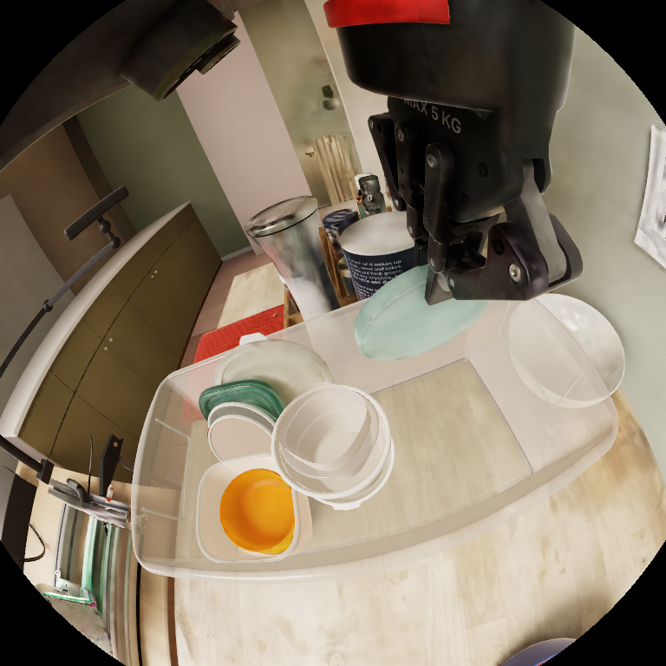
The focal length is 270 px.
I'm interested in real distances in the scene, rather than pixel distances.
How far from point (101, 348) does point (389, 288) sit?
5.837 feet

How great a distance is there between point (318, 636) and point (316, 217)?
363mm

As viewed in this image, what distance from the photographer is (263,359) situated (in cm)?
23.1

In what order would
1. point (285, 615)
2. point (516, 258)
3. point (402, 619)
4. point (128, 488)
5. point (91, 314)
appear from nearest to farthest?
1. point (516, 258)
2. point (402, 619)
3. point (285, 615)
4. point (128, 488)
5. point (91, 314)

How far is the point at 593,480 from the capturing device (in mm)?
138

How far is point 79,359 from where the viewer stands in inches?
40.40

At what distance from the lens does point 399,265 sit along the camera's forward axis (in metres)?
0.21

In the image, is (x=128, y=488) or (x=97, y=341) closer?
(x=128, y=488)

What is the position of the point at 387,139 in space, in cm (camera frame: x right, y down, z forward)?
(2.8, -10.0, 11.3)

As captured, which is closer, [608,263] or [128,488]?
[608,263]

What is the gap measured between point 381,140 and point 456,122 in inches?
2.78

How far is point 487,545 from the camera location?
148 millimetres

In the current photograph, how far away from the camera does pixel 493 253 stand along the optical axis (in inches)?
2.77

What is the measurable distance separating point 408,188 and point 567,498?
0.28m

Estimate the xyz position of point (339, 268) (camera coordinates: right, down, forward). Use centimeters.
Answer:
(0.8, -8.2, 33.5)

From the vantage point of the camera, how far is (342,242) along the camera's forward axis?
23.4cm

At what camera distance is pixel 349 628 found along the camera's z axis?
4.98 inches
